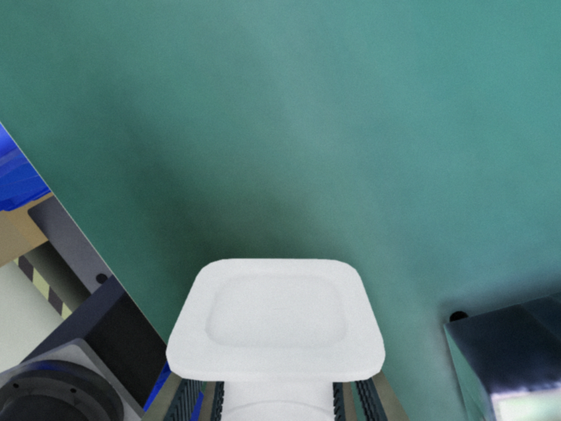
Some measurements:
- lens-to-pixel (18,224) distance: 72.7 centimeters
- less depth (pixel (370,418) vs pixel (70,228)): pixel (370,418)
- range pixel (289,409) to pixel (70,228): 76.3 centimeters
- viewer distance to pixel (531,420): 19.5 centimeters
